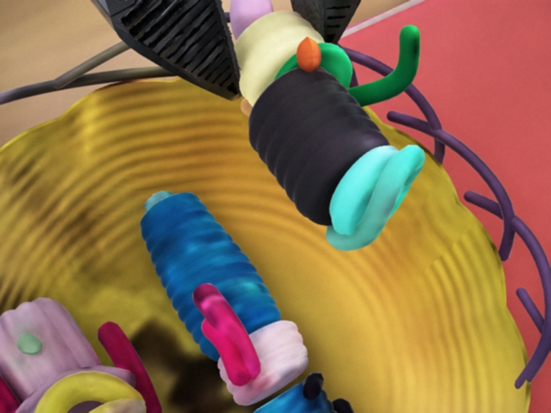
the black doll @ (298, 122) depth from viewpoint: 27.4 centimeters
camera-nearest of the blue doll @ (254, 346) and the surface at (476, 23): the blue doll @ (254, 346)
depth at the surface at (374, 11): 45.7 centimeters
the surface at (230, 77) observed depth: 29.4 centimeters
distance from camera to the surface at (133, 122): 38.3 centimeters
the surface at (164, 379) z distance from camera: 38.1 centimeters
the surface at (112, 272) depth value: 39.4 centimeters
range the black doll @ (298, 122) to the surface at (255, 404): 13.7 centimeters
